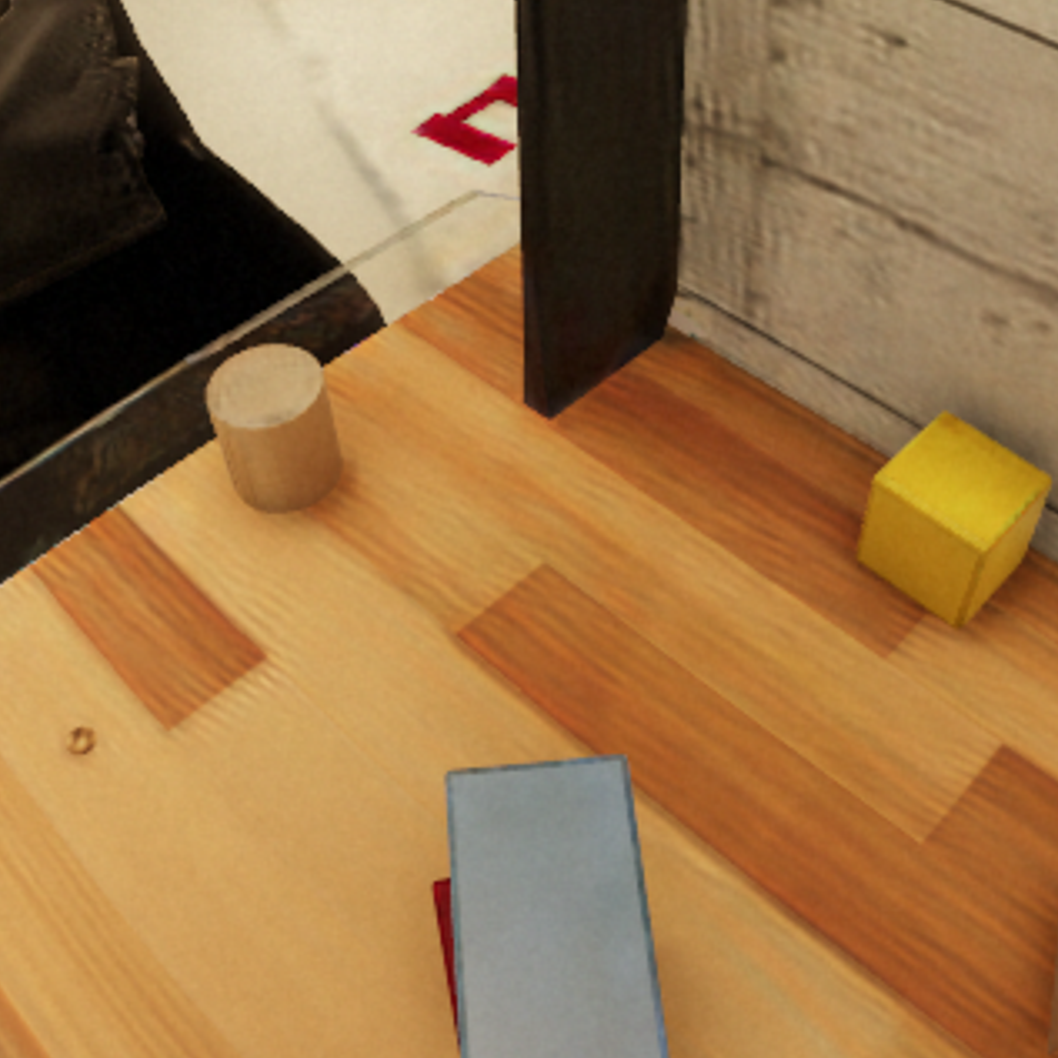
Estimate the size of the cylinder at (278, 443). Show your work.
Real span ≈ 3.9 cm
Edges: (254, 347), (295, 509)
Apparent span = √((295 − 254)² + (509 − 347)²) = 167 px
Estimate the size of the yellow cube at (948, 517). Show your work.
Real span ≈ 3.9 cm
Edges: (900, 590), (997, 444)
Apparent span = √((997 − 900)² + (590 − 444)²) = 175 px
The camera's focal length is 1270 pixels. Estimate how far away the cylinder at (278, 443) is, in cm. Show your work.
Distance from the camera = focal length × real span ÷ apparent span = 1270 × 3.9 ÷ 167 = 29.7 cm
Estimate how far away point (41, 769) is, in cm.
25.0
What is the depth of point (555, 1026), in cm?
15.6
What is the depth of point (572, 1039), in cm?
15.5
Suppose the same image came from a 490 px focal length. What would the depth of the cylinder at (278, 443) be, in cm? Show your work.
Distance from the camera = focal length × real span ÷ apparent span = 490 × 3.9 ÷ 167 = 11.4 cm
